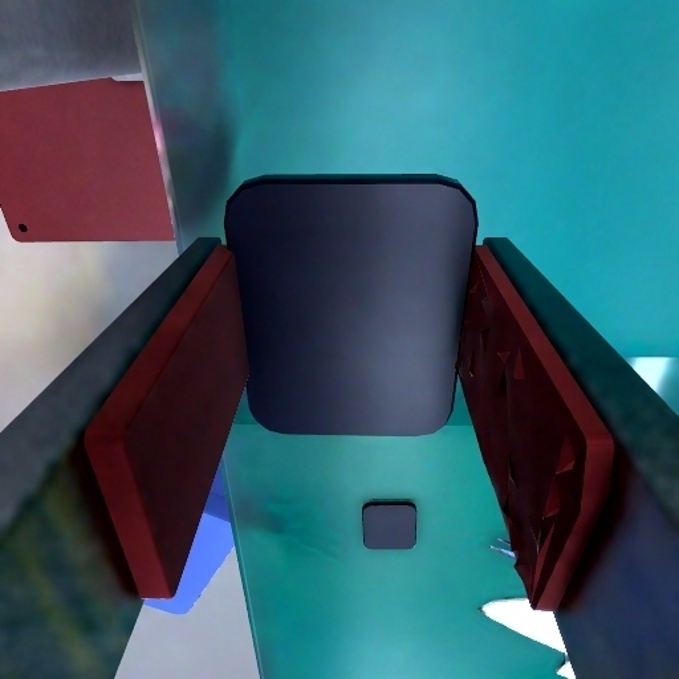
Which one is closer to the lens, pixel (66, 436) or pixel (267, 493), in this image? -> pixel (66, 436)
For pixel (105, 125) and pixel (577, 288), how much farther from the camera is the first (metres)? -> 0.379 m behind.
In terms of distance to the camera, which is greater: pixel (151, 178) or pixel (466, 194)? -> I think pixel (151, 178).
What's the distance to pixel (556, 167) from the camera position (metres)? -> That's 0.208 m.
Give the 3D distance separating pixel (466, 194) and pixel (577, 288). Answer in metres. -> ~0.197 m
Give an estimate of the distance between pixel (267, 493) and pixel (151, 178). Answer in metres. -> Straight line: 0.497 m.
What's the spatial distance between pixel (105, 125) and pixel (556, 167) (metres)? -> Approximately 0.594 m.
